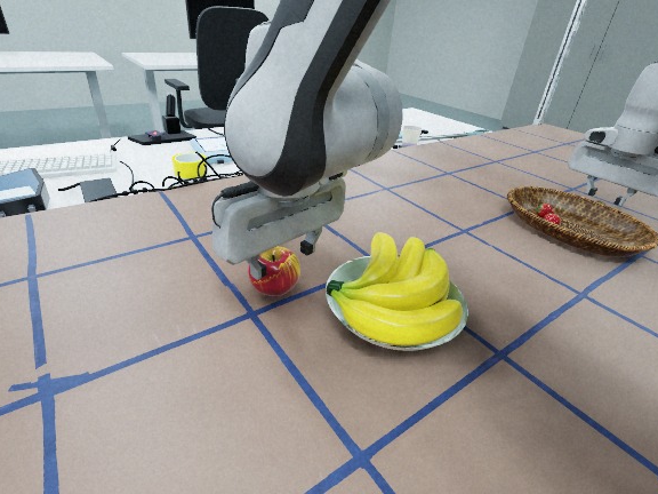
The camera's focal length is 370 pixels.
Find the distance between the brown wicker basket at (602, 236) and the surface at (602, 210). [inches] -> 2.9
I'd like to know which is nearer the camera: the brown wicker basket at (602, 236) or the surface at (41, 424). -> surface at (41, 424)
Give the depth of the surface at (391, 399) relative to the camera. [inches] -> 16.7
